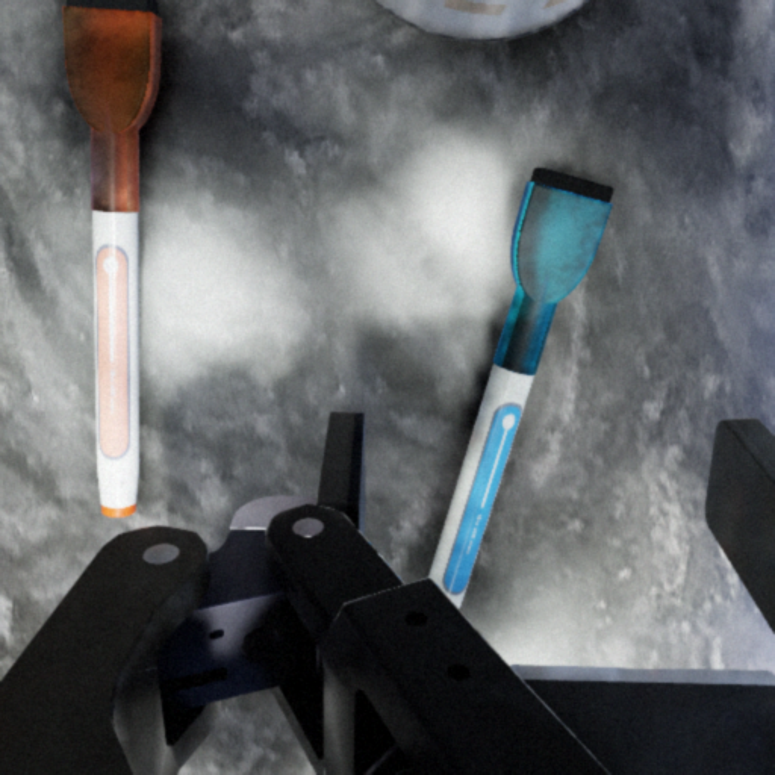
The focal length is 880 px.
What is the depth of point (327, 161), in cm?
20.4
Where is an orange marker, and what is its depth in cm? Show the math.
Location: (112, 462)
Edge pixels: (115, 133), (115, 517)
Span in pixels = 517 - 133 = 384 px
True span ≈ 9.0 cm
Distance from the camera = focal length · true span / span in pixels = 880 · 9.0 / 384 = 20.6 cm
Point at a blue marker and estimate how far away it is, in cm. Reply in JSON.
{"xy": [483, 468], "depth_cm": 20.9}
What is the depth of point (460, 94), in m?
0.201
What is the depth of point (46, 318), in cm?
21.1
